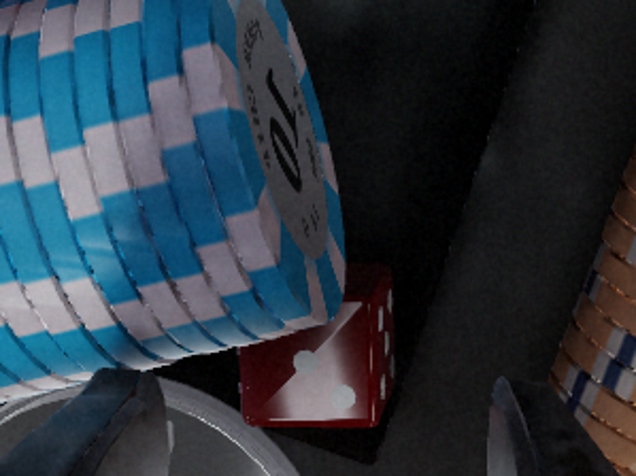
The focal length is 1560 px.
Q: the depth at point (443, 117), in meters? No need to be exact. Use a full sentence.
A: The range from the camera to point (443, 117) is 0.18 m.
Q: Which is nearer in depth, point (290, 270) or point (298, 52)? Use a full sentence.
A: In the depth comparison of point (290, 270) and point (298, 52), the closer one is point (290, 270).
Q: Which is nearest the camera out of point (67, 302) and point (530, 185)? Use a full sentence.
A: Looking at point (67, 302) and point (530, 185), the camera sits closer to point (67, 302).
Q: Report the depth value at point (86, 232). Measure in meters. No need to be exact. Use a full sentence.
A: The estimated depth of point (86, 232) from the camera is 0.14 m.
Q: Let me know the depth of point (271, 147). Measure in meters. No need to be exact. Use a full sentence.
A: The distance from the camera to point (271, 147) is 0.15 m.
